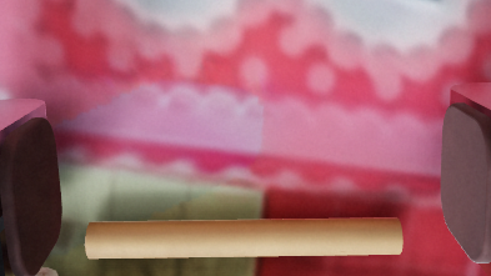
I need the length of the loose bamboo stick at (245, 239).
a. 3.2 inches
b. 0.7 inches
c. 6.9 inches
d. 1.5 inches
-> a. 3.2 inches
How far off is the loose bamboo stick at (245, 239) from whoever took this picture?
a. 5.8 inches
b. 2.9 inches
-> a. 5.8 inches
